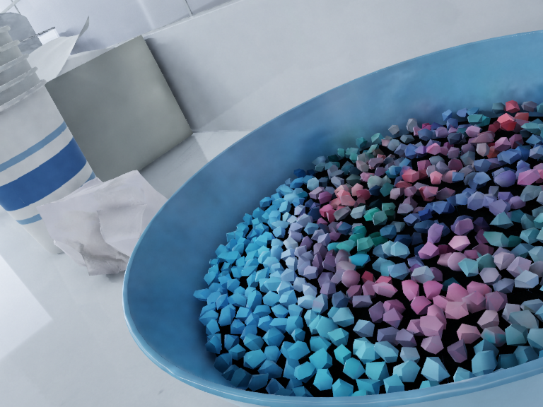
**Question:** Where along the depth axis is pixel (254, 117), counting from the camera? Tell me briefly.
**Answer:** It's about 17.6 inches away.

**Question:** Where along the depth axis is pixel (399, 69), counting from the camera? Tell me briefly.
**Answer:** It's about 8.7 inches away.

**Question:** Where along the depth axis is pixel (181, 213), counting from the camera? Tell me briefly.
**Answer:** It's about 7.7 inches away.

**Question:** Where along the depth axis is pixel (458, 50), counting from the camera? Tell me briefly.
**Answer:** It's about 8.2 inches away.

